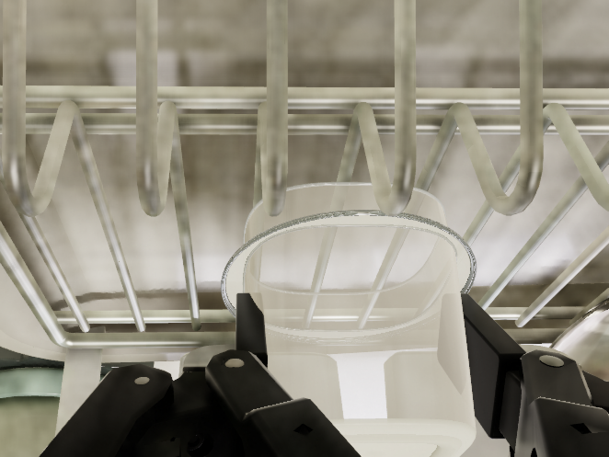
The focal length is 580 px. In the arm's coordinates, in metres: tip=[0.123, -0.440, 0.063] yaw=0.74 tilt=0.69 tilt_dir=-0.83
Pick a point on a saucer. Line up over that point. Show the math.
Saucer: pixel (44, 386)
Where the gripper would land: (331, 186)
Error right in the picture ≈ -0.136 m
Error up in the picture ≈ -0.164 m
Picture right, in the arm's axes = (cos(yaw), sin(yaw)) = (cos(0.74), sin(0.74)) = (0.738, 0.674)
Picture up, in the arm's axes = (-sin(yaw), cos(yaw)) = (-0.674, 0.738)
Move = error right × picture right + error up × picture up = -0.136 × (0.738, 0.674) + (-0.164) × (-0.674, 0.738) = (0.010, -0.213) m
Goal = tip + move = (0.123, -0.440) + (0.010, -0.213) = (0.133, -0.653) m
Length of the move = √(0.010² + (-0.213)²) = 0.213 m
Lined up before the move (within 0.02 m)? 0.213 ≥ 0.02, so no
